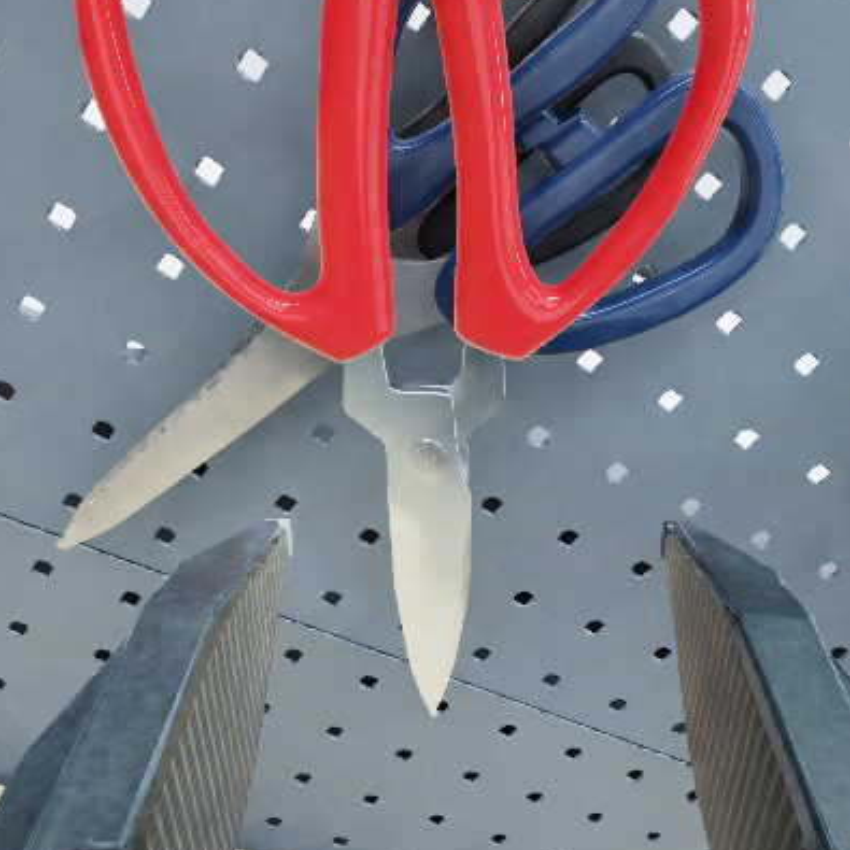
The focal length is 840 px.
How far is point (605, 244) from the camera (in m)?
0.13
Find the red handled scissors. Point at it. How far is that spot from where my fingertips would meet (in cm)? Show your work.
Where the fingertips would meet: pixel (468, 535), depth ≈ 11.4 cm
Red handled scissors: pixel (403, 420), depth ≈ 14.7 cm
Ahead = object depth − fingertip depth = 14.7 − 11.4 = 3.3 cm
Right of the fingertips ≈ -1.2 cm
Down from the fingertips ≈ -1.4 cm
Total distance = √(ahead² + right² + down²) = √(3.3² + (-1.2)² + (-1.4)²) = 3.8 cm
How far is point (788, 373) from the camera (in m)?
0.21
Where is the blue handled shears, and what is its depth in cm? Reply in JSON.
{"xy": [556, 65], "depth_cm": 14.5}
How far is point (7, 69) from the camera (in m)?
0.17
